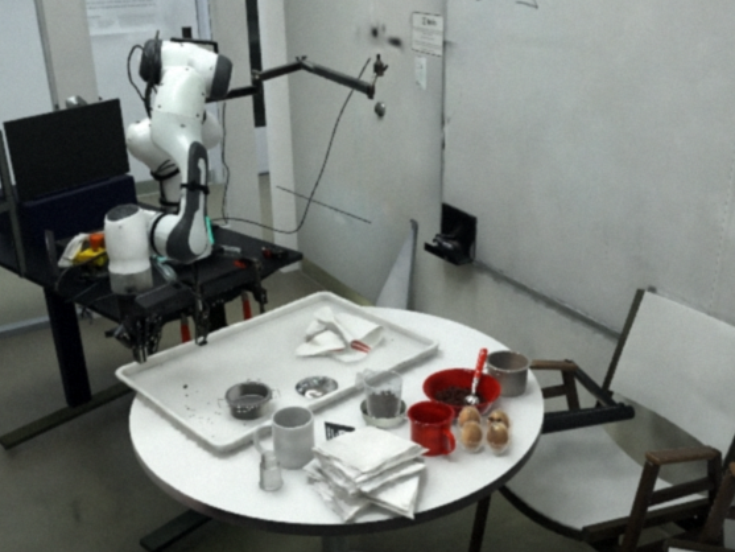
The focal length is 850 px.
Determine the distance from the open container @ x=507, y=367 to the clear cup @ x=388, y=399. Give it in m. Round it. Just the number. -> 0.3
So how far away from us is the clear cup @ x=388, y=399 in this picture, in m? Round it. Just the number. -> 1.8
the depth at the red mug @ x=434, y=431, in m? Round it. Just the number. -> 1.6
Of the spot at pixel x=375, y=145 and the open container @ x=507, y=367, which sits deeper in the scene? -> spot at pixel x=375, y=145
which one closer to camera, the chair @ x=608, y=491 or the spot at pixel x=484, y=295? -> chair @ x=608, y=491
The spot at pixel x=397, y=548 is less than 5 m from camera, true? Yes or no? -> yes
